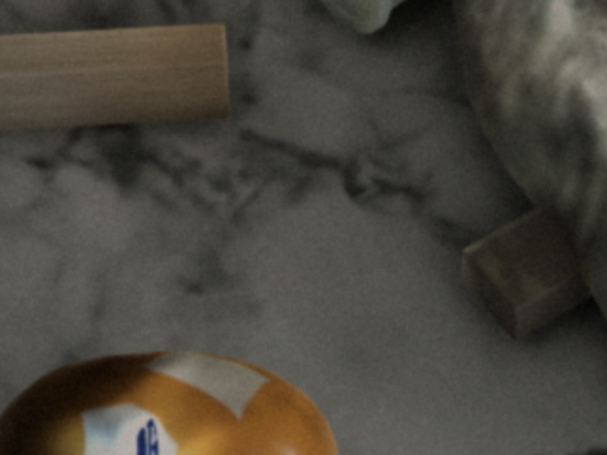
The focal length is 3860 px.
What distance is there between the wooden block @ (549, 279) and point (8, 143), in centimeters? Answer in a sentence. Answer: The distance is about 16.2 centimeters.
Give me the range from the camera to the wooden block @ (549, 279). [centimeters] Tell me briefly. Answer: Approximately 103.5 centimeters.
Where along the depth axis is point (446, 15), counting from the camera, in centimeters? Answer in a sentence. Answer: The camera is 111.1 centimeters from point (446, 15).
Tell me the distance from the viewpoint to point (8, 143). [centimeters] Tell me briefly. Answer: 108.8 centimeters from the camera.
In this picture, how far from the camera is point (213, 158), in centimeters? Answer in a sentence. Answer: The camera is 108.2 centimeters from point (213, 158).
Distance from point (504, 301) to point (446, 15), in centimeters? Tell me briefly. Answer: About 11.3 centimeters apart.
Estimate the distance between the camera and point (301, 311). [centimeters] Tell me briefly. Answer: 105.1 centimeters or so.
So how far away from us is point (504, 301) in this picture, in centimeters? Tell me briefly. Answer: Approximately 103.3 centimeters.
